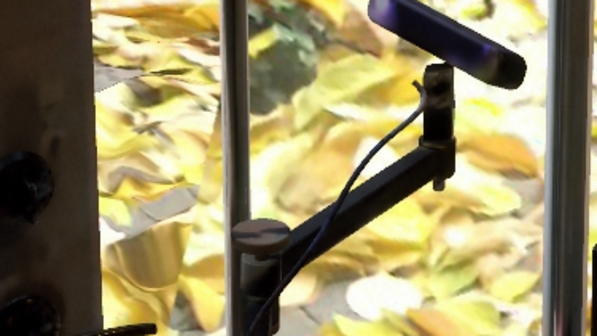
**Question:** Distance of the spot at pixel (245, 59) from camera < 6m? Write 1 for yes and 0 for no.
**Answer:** 1

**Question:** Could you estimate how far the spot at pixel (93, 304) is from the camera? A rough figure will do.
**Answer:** 3.5m

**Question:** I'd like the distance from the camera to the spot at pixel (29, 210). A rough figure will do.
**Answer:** 3.4m

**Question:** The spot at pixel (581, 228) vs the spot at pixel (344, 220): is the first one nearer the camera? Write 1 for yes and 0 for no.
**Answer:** 0

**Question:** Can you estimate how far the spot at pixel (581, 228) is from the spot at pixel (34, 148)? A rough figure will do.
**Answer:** 0.6m

